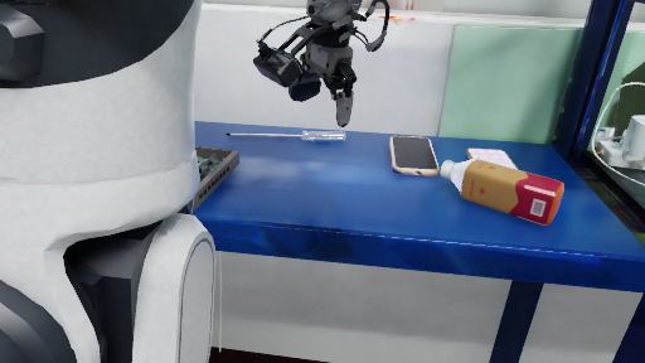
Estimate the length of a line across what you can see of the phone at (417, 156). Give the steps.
Real size ≈ 8.5 cm
Edges: (390, 156), (435, 156)
Apparent size = 435 − 390 = 45 px
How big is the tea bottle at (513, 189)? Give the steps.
Real size ≈ 16.4 cm
Edges: (451, 169), (559, 205)
Apparent size = √((559 − 451)² + (205 − 169)²) = 114 px
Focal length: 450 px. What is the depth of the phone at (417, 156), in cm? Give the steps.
Depth = focal length × real size / apparent size = 450 × 8.5 / 45 = 85.0 cm
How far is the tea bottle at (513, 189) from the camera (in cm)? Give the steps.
Depth = focal length × real size / apparent size = 450 × 16.4 / 114 = 64.7 cm
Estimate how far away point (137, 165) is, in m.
0.346
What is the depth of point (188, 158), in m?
0.403
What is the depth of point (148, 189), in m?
0.352
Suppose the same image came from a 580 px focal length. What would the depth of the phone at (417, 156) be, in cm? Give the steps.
Depth = focal length × real size / apparent size = 580 × 8.5 / 45 = 109.6 cm
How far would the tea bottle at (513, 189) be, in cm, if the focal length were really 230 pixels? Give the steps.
Depth = focal length × real size / apparent size = 230 × 16.4 / 114 = 33.1 cm
